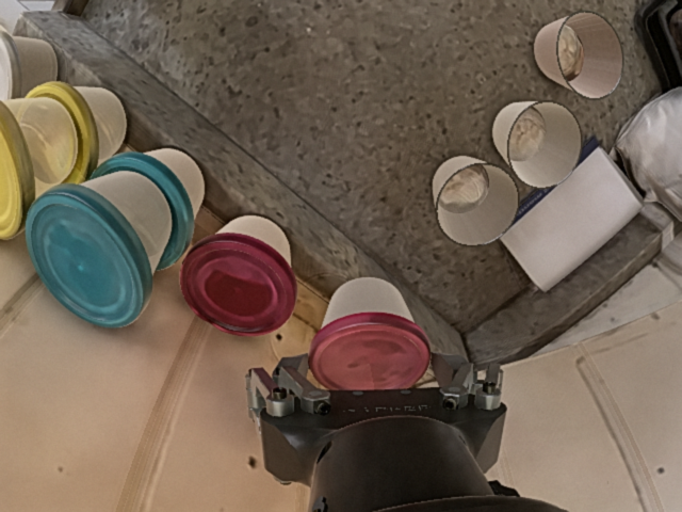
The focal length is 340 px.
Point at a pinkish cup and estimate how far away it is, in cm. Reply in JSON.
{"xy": [564, 54], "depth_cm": 21.8}
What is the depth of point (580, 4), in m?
0.20
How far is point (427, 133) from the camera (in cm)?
28.1
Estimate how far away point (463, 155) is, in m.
0.29
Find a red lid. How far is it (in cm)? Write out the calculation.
Position in the image: (368, 365)
Edges: (308, 351), (430, 351)
Size in the image = 430 - 308 = 122 px
True size ≈ 7.7 cm
Depth = focal length · true size / size in the image = 340 · 7.7 / 122 = 21.5 cm
